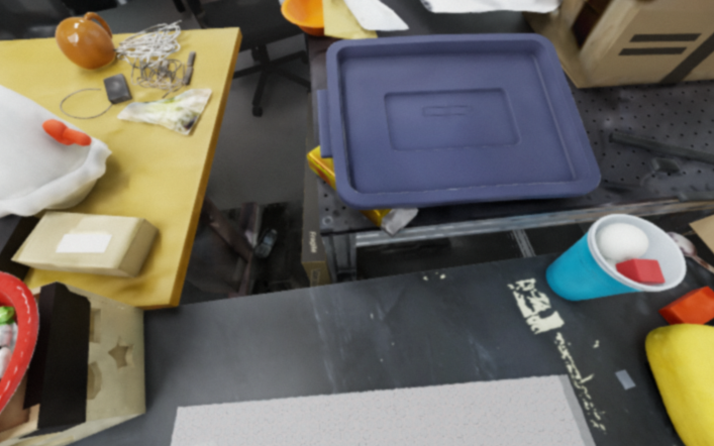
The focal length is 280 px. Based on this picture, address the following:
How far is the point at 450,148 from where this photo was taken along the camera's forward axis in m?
0.393

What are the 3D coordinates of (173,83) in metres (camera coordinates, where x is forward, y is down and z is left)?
(0.641, -0.326, 0.432)

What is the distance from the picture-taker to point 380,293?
0.424 meters

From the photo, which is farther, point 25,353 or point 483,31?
point 483,31

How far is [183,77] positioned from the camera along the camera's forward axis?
63.5cm

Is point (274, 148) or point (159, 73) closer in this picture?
point (159, 73)

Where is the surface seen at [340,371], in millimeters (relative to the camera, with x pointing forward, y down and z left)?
(371, 201, 23)

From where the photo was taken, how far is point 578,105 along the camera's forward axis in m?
0.513

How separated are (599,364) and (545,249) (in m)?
1.022

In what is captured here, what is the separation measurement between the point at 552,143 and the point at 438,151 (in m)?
0.170

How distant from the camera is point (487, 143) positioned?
0.405 meters

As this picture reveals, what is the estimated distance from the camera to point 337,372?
371 mm

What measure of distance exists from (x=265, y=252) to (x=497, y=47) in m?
1.056

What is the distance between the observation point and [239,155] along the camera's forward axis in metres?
1.527

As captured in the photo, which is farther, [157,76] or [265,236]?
[265,236]

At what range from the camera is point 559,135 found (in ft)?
1.349

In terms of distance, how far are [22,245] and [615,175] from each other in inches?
35.16
